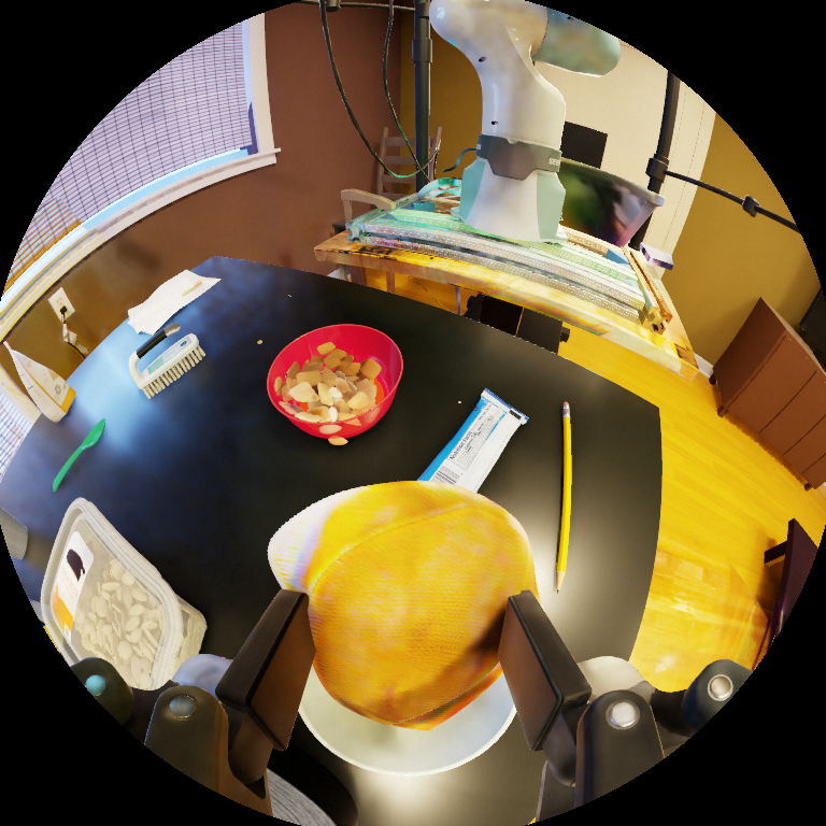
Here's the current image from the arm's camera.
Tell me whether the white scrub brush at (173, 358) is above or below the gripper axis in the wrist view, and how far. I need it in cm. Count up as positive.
+11.4
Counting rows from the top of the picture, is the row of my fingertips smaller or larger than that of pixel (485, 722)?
smaller
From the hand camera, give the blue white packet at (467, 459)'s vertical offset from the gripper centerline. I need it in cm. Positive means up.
+1.1
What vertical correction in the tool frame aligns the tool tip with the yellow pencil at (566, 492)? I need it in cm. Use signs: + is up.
-1.8
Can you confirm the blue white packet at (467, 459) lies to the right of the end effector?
yes
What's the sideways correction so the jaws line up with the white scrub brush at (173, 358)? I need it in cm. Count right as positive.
-29.9
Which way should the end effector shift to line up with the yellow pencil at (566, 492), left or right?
right
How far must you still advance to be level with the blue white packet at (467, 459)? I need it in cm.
16.3
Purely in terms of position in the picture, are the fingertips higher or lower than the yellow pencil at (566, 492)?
lower
